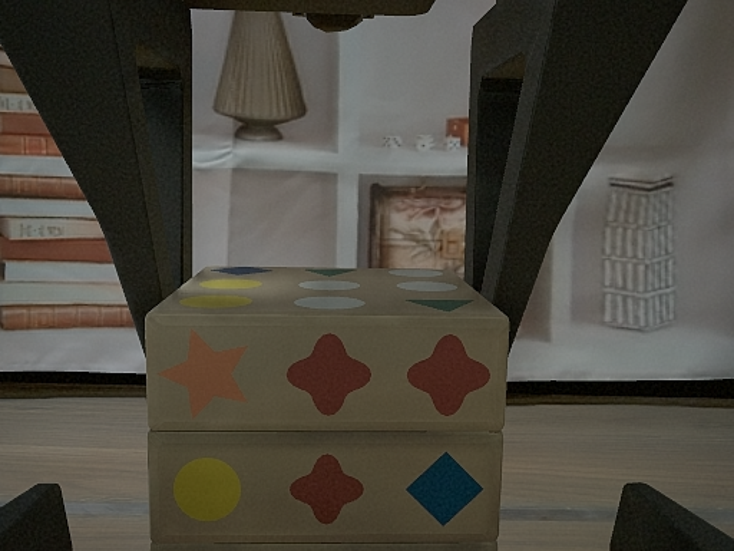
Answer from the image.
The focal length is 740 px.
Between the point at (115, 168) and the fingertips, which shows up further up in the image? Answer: The point at (115, 168)
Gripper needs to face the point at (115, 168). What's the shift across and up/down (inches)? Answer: Left by 1.3 in; up by 1.7 in
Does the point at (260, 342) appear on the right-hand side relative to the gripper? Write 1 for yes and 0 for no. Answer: 0
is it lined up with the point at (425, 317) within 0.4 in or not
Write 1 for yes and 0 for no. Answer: 0
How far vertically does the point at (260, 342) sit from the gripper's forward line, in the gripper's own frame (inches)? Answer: Up by 0.8 in
